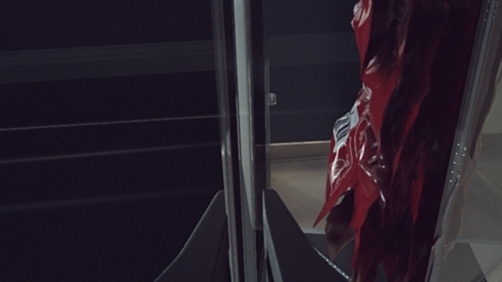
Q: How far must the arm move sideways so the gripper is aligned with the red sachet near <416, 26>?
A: Right: 4.6 centimetres.
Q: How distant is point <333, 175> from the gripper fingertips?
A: 6.7 centimetres.
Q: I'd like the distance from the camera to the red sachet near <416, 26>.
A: 11.1 centimetres.
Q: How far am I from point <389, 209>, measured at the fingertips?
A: 5.0 centimetres.
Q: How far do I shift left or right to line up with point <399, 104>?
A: Right: 4.9 centimetres.
